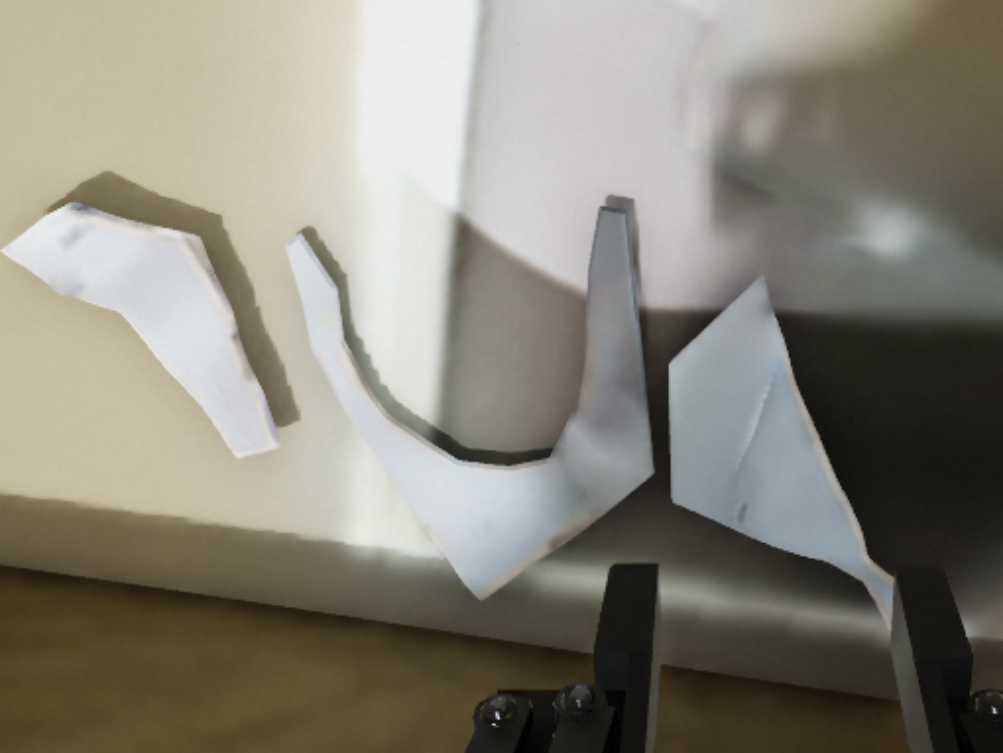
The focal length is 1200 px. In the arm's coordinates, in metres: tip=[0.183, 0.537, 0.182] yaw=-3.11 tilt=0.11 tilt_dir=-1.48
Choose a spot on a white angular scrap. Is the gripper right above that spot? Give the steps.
White angular scrap: at (718, 461)
Spot straight below the gripper: (759, 370)
Offset right in the picture ≈ -0.009 m
Offset up in the picture ≈ -0.024 m
Picture right, in the arm's axes = (cos(yaw), sin(yaw)) = (cos(-3.11), sin(-3.11)) = (-1.000, -0.032)
Picture up, in the arm's axes = (-sin(yaw), cos(yaw)) = (0.032, -1.000)
Move = offset right × picture right + offset up × picture up = -0.009 × (-1.000, -0.032) + (-0.024) × (0.032, -1.000) = (0.008, 0.024) m
Target = tip + move = (0.183, 0.537) + (0.008, 0.024) = (0.191, 0.561) m
Distance to move = √(0.008² + 0.024²) = 0.025 m
Lined up (within 0.02 m)? 0.025 ≥ 0.02, so no
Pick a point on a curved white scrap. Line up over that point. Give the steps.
Curved white scrap: at (598, 457)
Spot straight below the gripper: (759, 370)
Offset right in the picture ≈ -0.038 m
Offset up in the picture ≈ -0.024 m
Picture right, in the arm's axes = (cos(yaw), sin(yaw)) = (cos(-3.11), sin(-3.11)) = (-1.000, -0.032)
Picture up, in the arm's axes = (-sin(yaw), cos(yaw)) = (0.032, -1.000)
Move = offset right × picture right + offset up × picture up = -0.038 × (-1.000, -0.032) + (-0.024) × (0.032, -1.000) = (0.037, 0.025) m
Target = tip + move = (0.183, 0.537) + (0.037, 0.025) = (0.220, 0.562) m
Distance to move = √(0.037² + 0.025²) = 0.045 m
Lined up to begin with (within 0.02 m)? 0.045 ≥ 0.02, so no
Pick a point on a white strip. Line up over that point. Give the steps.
White strip: at (185, 313)
Spot straight below the gripper: (759, 370)
Offset right in the picture ≈ -0.132 m
Offset up in the picture ≈ 0.011 m
Picture right, in the arm's axes = (cos(yaw), sin(yaw)) = (cos(-3.11), sin(-3.11)) = (-1.000, -0.032)
Picture up, in the arm's axes = (-sin(yaw), cos(yaw)) = (0.032, -1.000)
Move = offset right × picture right + offset up × picture up = -0.132 × (-1.000, -0.032) + 0.011 × (0.032, -1.000) = (0.132, -0.007) m
Target = tip + move = (0.183, 0.537) + (0.132, -0.007) = (0.315, 0.530) m
Distance to move = √(0.132² + (-0.007)²) = 0.132 m
Lined up to begin with (within 0.02 m)? 0.132 ≥ 0.02, so no
